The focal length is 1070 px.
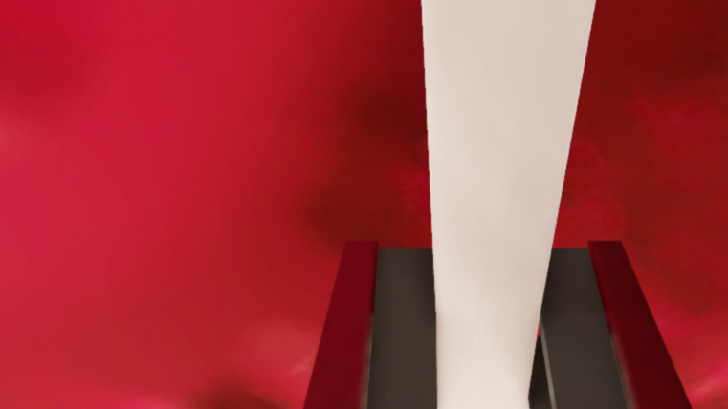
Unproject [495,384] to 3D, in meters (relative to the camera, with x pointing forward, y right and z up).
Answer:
(0.136, 0.017, -0.023)

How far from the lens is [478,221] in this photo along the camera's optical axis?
0.376ft

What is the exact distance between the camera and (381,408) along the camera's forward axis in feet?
0.37

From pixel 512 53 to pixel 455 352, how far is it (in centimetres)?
4.6

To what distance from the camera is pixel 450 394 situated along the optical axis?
0.454ft

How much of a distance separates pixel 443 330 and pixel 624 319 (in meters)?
0.02

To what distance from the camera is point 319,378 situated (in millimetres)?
117

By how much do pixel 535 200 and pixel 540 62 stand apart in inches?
0.72

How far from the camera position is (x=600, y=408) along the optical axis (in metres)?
0.11

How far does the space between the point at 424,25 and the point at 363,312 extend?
42 millimetres

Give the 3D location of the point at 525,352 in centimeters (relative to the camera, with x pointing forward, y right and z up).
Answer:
(13.1, 2.0, -1.8)

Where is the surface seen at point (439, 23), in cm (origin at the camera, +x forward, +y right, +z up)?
(9.7, 0.7, 1.6)

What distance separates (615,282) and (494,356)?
0.02m

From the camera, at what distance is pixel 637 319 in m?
0.12

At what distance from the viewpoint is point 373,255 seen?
138 mm

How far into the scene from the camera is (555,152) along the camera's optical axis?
107mm

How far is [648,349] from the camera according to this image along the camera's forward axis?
0.391 ft

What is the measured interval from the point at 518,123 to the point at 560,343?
3.1 cm
